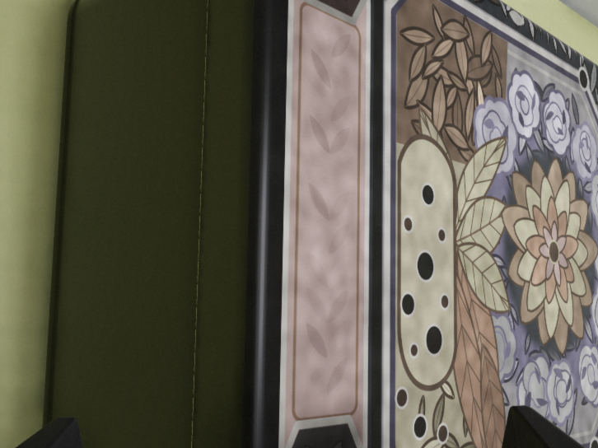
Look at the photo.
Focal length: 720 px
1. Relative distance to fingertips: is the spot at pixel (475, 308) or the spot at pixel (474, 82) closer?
spot at pixel (475, 308)
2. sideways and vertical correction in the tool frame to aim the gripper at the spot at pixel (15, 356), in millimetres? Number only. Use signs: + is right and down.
[-61, 14]
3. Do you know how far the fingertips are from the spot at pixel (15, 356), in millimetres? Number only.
74
